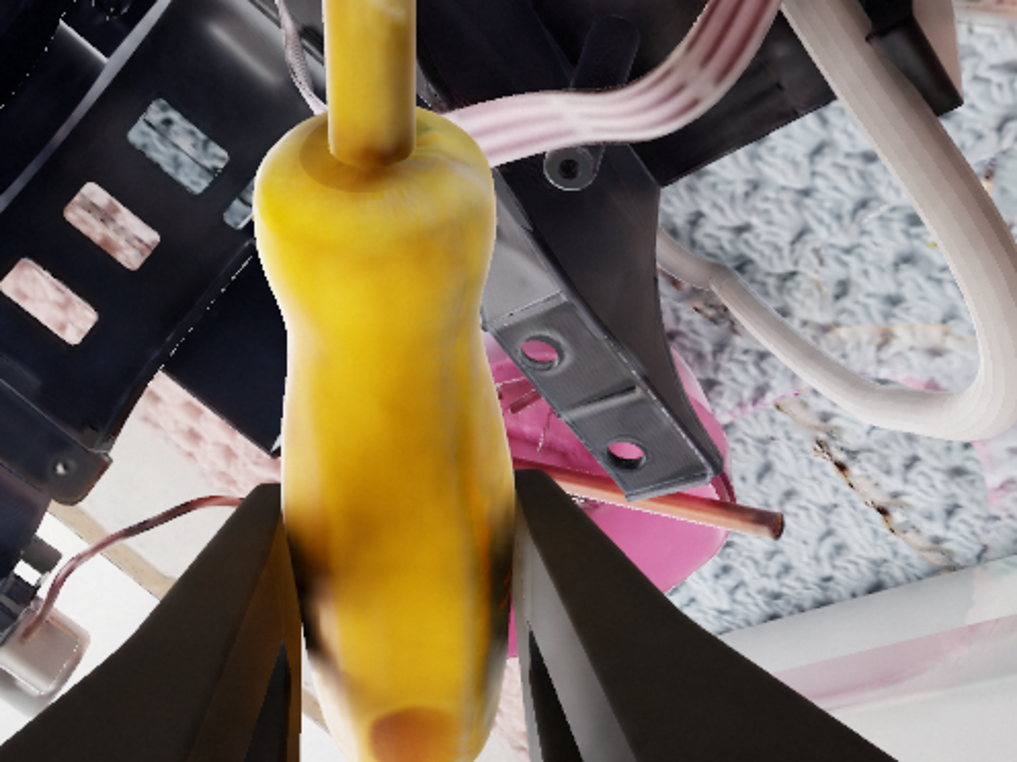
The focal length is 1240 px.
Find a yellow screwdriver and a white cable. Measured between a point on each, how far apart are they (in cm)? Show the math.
Yellow screwdriver: at (355, 496), depth ≈ 9.2 cm
White cable: at (985, 259), depth ≈ 14.2 cm
Gap across the image ≈ 7.4 cm
Depth gap = 14.2 - 9.2 = 5.0 cm
Total distance = sqrt(gap across the image^2 + depth gap^2) = sqrt(7.4^2 + 5.0^2) = 8.9 cm
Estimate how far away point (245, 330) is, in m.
0.349
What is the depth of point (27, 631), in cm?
28.6
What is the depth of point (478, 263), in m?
0.081
